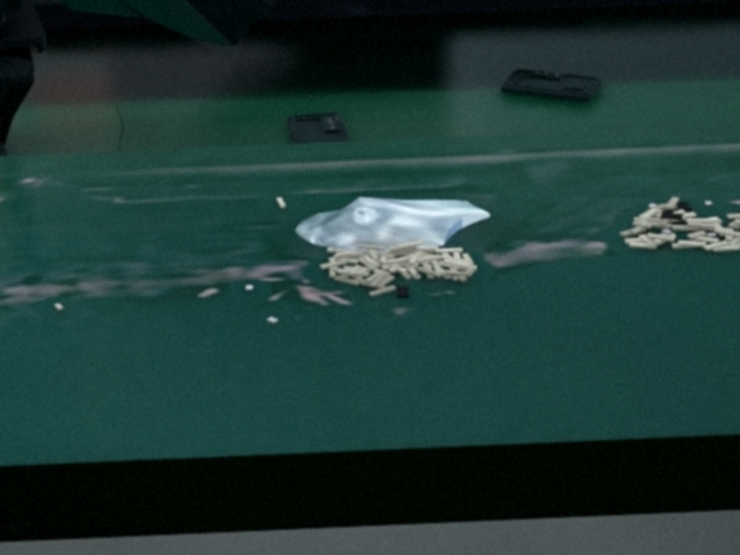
What's the z-distance of the translucent plastic bag near (380, 223) from the camera? [m] Number only.
1.18
What's the z-distance of point (269, 84) from the camera? [m] Number only.
1.47
What's the z-distance of point (599, 76) from the camera? [m] Number only.
1.48
What's the z-distance of point (565, 507) from the camera? [m] Number only.
0.99
What's the z-distance of point (634, 32) from the camera? [m] Number only.
1.57
What's the z-distance of point (218, 126) from the camera? [m] Number only.
1.40
How far is point (722, 105) located from the translucent plastic bag near (380, 223)? [m] Number only.
0.35
